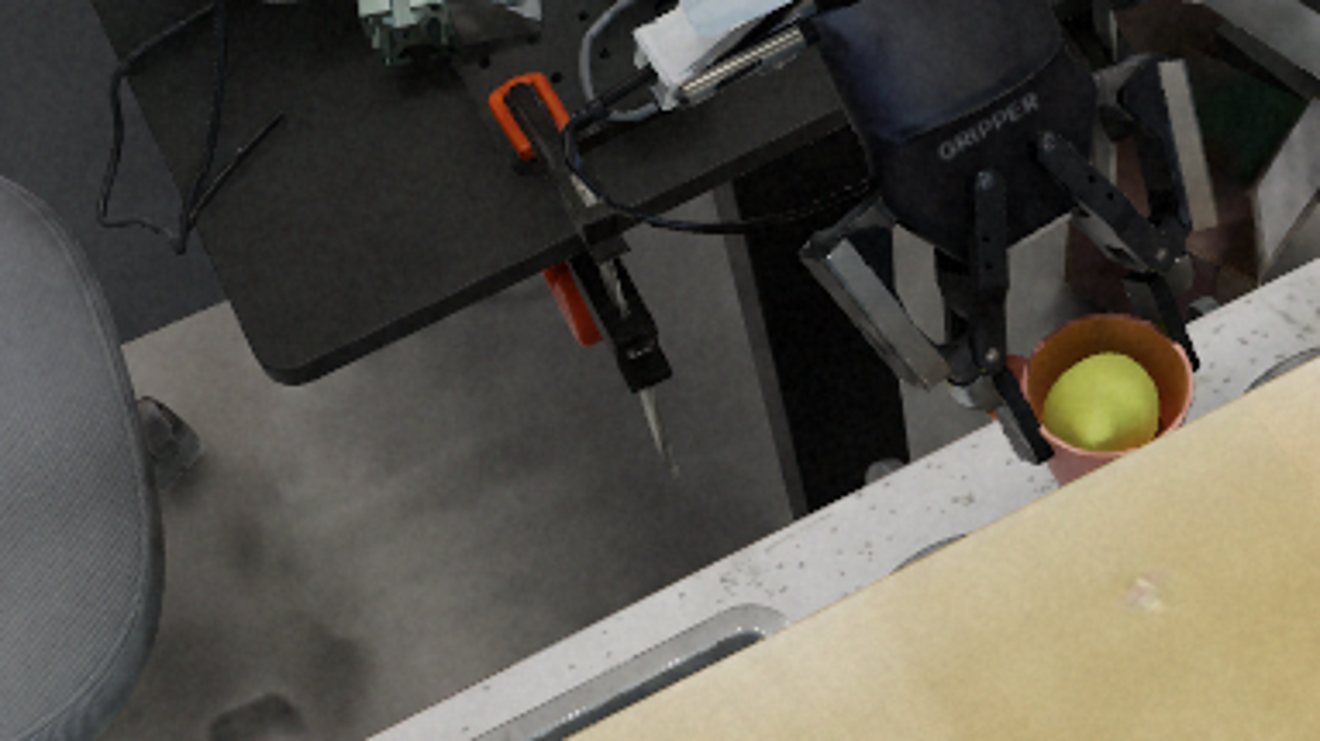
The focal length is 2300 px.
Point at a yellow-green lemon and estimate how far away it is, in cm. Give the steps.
Location: (1125, 404)
Opposite edges: (1044, 403), (1158, 403)
Apparent size = 1158 - 1044 = 114 px
True size ≈ 3.8 cm
Distance = focal length * true size / apparent size = 2300 * 3.8 / 114 = 76.7 cm
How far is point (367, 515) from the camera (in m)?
1.780
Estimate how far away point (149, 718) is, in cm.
172.6
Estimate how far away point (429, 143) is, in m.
1.059
